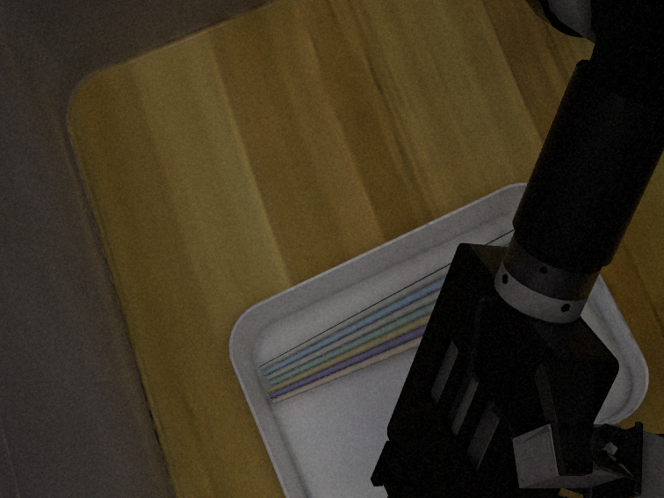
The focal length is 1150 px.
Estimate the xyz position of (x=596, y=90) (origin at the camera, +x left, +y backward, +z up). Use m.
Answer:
(-0.115, -0.498, 0.069)

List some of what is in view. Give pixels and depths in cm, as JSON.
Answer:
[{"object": "pale yellow chopstick", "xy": [395, 334], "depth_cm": 90.2}, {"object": "light blue chopstick", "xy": [372, 318], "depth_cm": 90.9}, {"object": "pale grey chopstick", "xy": [400, 295], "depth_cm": 90.9}]

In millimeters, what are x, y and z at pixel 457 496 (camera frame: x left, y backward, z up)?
(-64, -585, -126)

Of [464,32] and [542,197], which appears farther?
[464,32]

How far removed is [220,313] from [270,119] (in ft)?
0.565

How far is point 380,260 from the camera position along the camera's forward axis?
90.5 centimetres

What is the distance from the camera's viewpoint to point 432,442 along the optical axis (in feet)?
2.005

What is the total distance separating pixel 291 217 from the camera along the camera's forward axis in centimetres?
95.3

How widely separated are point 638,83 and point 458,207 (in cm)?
43.1

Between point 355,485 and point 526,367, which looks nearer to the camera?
point 526,367

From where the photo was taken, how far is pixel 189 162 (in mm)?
984

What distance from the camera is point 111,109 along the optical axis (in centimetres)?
101.1

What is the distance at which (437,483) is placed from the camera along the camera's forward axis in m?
0.603

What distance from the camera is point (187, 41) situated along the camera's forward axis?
3.331 feet

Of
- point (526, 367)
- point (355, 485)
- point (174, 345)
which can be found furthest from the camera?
point (174, 345)

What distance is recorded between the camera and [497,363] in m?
0.561

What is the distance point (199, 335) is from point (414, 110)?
25.8cm

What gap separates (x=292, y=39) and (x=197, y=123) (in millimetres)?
111
